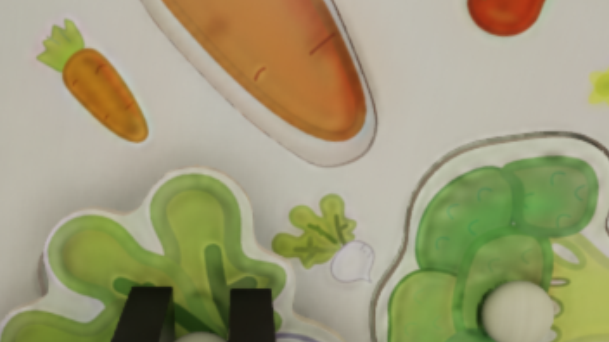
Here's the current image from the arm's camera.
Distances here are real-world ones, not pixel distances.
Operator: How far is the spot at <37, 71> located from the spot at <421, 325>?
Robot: About 9.0cm.
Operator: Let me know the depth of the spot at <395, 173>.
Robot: Maybe 13.0cm.
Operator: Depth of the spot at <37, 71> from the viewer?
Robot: Depth: 12.2cm.
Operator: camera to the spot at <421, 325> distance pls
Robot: 13.5cm from the camera.
